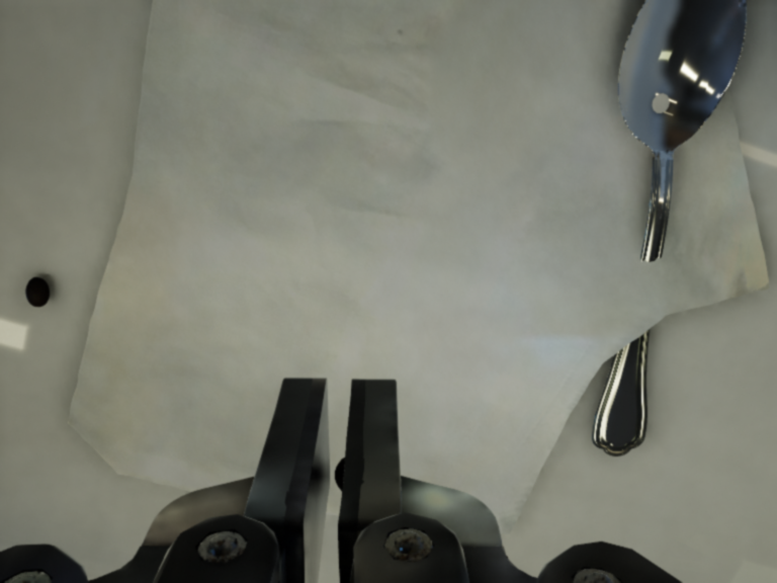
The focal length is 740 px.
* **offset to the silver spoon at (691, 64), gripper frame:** Right by 100 millimetres, then up by 48 millimetres, then forward by 128 millimetres.
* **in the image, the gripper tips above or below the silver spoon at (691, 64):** Below.
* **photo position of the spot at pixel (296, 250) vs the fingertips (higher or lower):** Higher.
